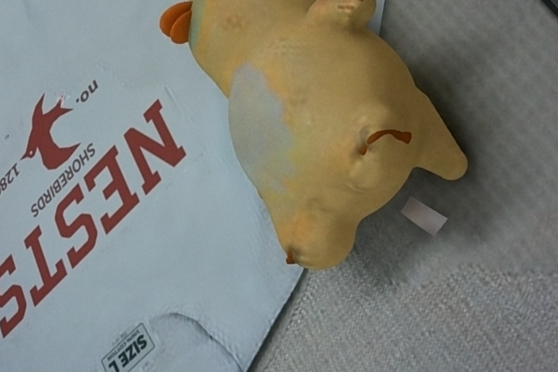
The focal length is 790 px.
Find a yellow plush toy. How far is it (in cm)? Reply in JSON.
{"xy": [252, 16], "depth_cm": 45.5}
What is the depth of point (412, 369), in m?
0.440
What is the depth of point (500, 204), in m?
0.433
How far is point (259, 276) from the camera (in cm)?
51.5
